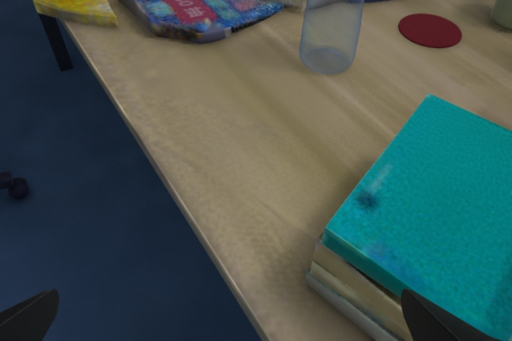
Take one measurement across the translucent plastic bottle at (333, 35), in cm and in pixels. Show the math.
Real span ≈ 7.0 cm
Opposite edges: (301, 31), (357, 38)
Apparent span = √((357 − 301)² + (38 − 31)²) = 56 px
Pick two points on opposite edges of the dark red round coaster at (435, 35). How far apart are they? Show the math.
Real span ≈ 9.1 cm
Opposite edges: (399, 23), (461, 38)
Apparent span = √((461 − 399)² + (38 − 23)²) = 64 px
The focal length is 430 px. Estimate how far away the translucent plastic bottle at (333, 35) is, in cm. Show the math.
Distance from the camera = focal length × real span / apparent span = 430 × 7.0 / 56 = 53.8 cm
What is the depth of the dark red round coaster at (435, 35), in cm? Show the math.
Distance from the camera = focal length × real span / apparent span = 430 × 9.1 / 64 = 61.1 cm
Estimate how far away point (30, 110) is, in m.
1.572
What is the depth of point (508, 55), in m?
0.604
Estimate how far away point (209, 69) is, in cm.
56.6
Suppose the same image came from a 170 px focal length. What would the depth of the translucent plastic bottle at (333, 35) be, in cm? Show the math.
Distance from the camera = focal length × real span / apparent span = 170 × 7.0 / 56 = 21.2 cm
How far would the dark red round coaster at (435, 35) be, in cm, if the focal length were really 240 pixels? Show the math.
Distance from the camera = focal length × real span / apparent span = 240 × 9.1 / 64 = 34.1 cm
